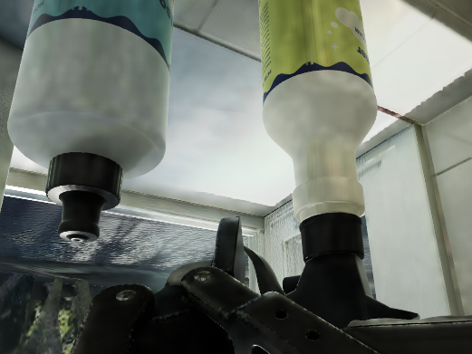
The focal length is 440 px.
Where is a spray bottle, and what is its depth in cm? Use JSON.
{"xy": [322, 29], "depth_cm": 24.4}
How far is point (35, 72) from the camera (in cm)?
16.1
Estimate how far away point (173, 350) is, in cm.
11.2
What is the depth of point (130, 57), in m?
0.172
